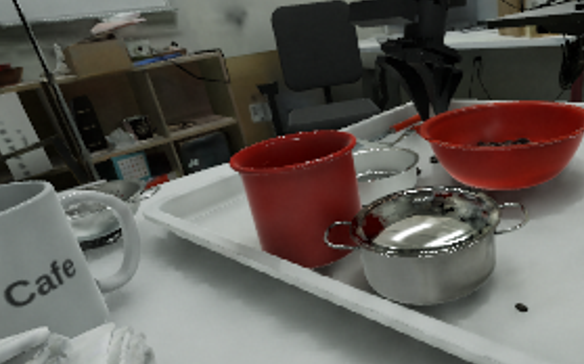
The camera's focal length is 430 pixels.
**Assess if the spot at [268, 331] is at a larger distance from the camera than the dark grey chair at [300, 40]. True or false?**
False

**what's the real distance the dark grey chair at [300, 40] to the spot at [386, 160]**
2024 mm

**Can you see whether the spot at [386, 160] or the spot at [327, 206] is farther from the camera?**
The spot at [386, 160]

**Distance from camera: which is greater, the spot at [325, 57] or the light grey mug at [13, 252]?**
The spot at [325, 57]

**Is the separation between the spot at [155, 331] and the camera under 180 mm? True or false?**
False

